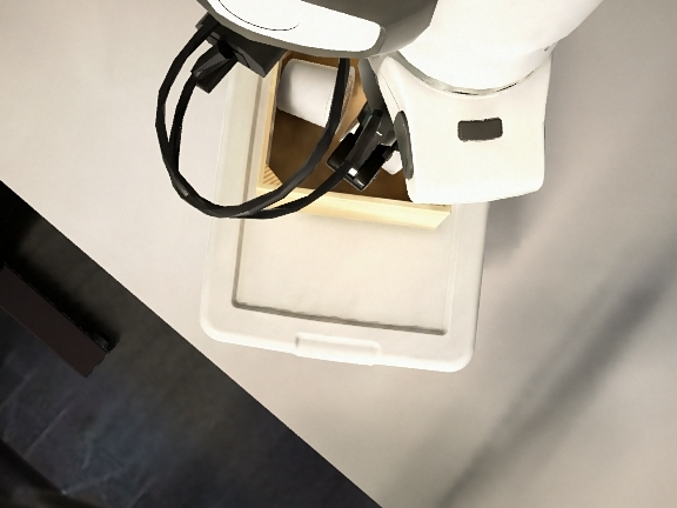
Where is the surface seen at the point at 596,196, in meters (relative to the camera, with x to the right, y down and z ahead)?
(0.229, -0.051, 0.793)

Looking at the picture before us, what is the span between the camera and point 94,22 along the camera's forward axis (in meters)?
0.783

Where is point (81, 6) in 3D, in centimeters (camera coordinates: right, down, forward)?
(-22.6, -21.8, 78.4)

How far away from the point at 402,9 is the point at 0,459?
1.641 metres

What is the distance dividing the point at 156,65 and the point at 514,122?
17.92 inches

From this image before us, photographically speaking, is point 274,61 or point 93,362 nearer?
point 274,61

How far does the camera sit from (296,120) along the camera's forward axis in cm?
65.8

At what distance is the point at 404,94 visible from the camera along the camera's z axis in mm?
401

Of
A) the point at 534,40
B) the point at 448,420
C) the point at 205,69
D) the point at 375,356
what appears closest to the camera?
the point at 534,40

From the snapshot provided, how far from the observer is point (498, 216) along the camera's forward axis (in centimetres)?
78.3

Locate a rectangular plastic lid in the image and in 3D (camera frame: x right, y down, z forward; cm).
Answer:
[368, 294], at (2.2, 2.9, 64.4)

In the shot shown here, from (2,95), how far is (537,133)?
20.74 inches

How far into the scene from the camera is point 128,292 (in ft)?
5.896

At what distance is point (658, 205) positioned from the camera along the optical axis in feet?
2.611

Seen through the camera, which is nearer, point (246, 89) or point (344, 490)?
point (246, 89)

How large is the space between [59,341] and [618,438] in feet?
4.031

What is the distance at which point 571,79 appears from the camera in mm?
809

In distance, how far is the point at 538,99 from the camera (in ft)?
1.344
